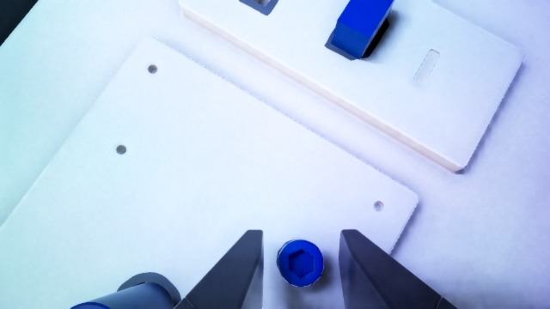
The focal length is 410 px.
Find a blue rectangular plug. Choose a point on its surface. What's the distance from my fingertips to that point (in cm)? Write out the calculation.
Where the fingertips would meet: pixel (301, 246), depth: about 10.8 cm
Blue rectangular plug: pixel (363, 27), depth: about 12.9 cm
Forward = object depth - fingertip depth = 12.9 - 10.8 = 2.1 cm
Right of the fingertips: about 2.1 cm
Down from the fingertips: about -6.5 cm
Straight-line distance = sqrt(forward^2 + right^2 + down^2) = sqrt(2.1^2 + 2.1^2 + (-6.5)^2) = 7.1 cm
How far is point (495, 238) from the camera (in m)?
0.14
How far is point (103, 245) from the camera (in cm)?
13.1
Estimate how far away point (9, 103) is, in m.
0.15
